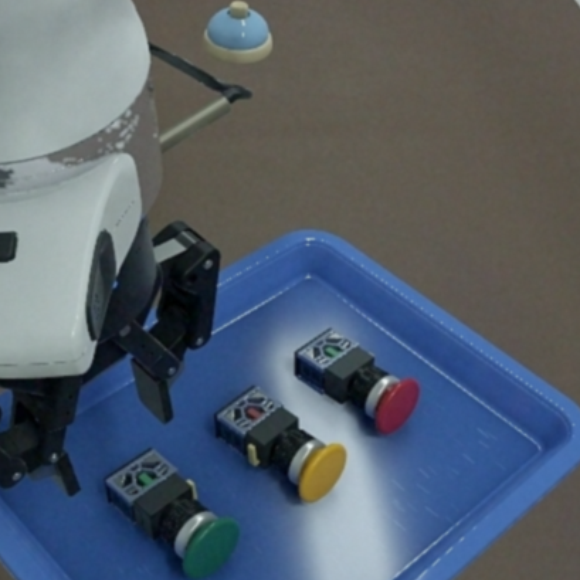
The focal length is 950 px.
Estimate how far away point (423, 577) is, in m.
0.509
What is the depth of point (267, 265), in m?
0.679
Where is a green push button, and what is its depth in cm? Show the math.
Location: (149, 497)
Edge pixels: (122, 466), (225, 561)
Span in pixels = √((225 − 122)² + (561 − 466)²) = 140 px
Actual span ≈ 8.1 cm
Distance = focal length × actual span / span in pixels = 950 × 8.1 / 140 = 55.0 cm
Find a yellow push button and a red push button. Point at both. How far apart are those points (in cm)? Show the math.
Yellow push button: at (275, 440), depth ≈ 56.5 cm
Red push button: at (326, 365), depth ≈ 60.8 cm
Offset across the image ≈ 5.6 cm
Depth offset = 60.8 − 56.5 = 4.3 cm
Straight-line distance = √(offset across the image² + depth offset²) = √(5.6² + 4.3²) = 7.1 cm
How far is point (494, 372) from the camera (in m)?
0.621
